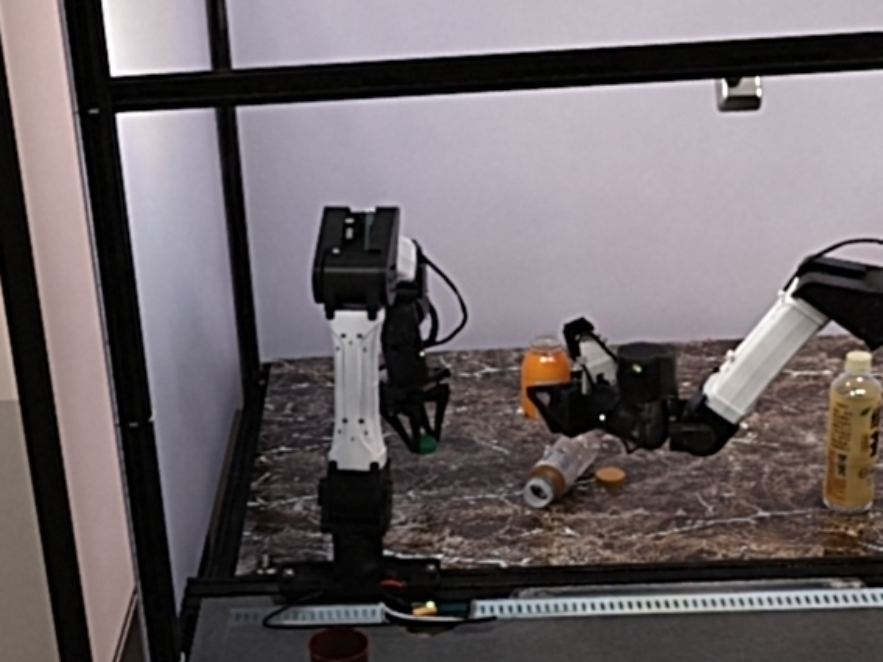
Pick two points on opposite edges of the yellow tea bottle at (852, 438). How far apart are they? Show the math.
Real size ≈ 6.2 cm
Opposite edges: (827, 437), (878, 441)
Size in the image = √((878 - 827)² + (441 - 437)²) = 51 px
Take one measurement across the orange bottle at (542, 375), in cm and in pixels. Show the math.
Real size ≈ 6.3 cm
Opposite edges: (521, 375), (569, 375)
Size in the image = 569 - 521 = 48 px
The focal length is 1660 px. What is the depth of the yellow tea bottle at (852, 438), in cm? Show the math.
Depth = focal length × real size / size in the image = 1660 × 6.2 / 51 = 201.8 cm
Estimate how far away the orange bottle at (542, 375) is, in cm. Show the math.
Depth = focal length × real size / size in the image = 1660 × 6.3 / 48 = 217.9 cm
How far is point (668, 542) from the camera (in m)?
2.122
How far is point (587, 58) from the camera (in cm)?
151.7
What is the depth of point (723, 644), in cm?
189.9
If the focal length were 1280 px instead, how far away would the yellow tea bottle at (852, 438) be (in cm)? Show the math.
Depth = focal length × real size / size in the image = 1280 × 6.2 / 51 = 155.6 cm
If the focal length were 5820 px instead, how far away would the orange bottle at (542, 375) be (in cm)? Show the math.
Depth = focal length × real size / size in the image = 5820 × 6.3 / 48 = 763.9 cm
